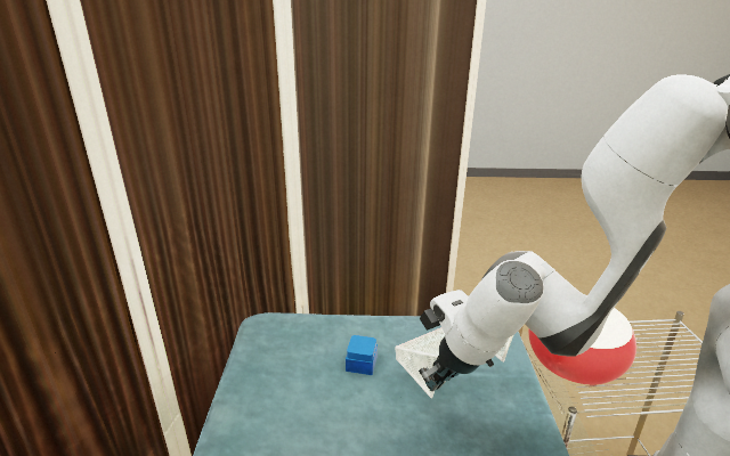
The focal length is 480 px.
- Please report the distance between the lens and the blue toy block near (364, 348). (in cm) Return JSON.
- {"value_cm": 107.4}
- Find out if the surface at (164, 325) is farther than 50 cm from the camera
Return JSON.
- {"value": true}
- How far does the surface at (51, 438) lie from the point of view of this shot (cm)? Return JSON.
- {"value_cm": 104.3}
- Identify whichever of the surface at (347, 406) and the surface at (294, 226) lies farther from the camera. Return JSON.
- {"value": "surface at (294, 226)"}
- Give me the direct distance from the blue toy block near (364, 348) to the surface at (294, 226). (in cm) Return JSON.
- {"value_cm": 47.9}
